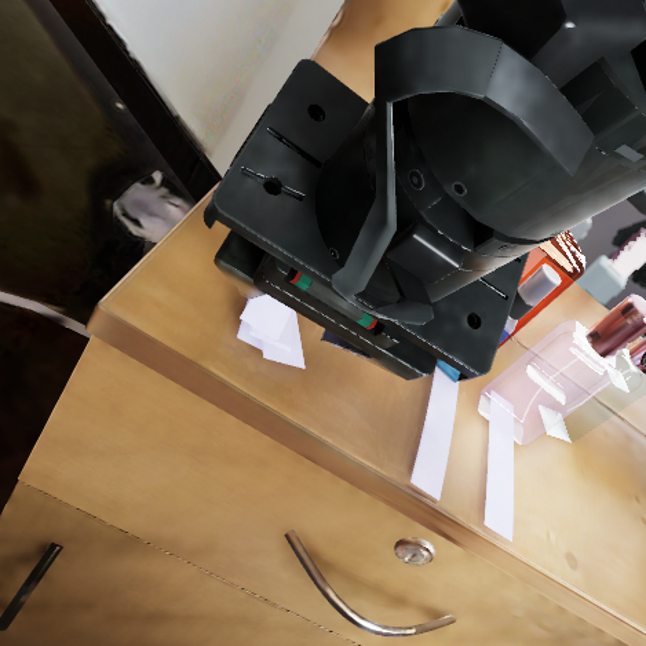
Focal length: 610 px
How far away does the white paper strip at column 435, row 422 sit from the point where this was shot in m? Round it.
0.31 meters.

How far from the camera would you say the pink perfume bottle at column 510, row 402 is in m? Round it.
0.32 meters.

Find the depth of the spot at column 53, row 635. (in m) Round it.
0.48 meters.

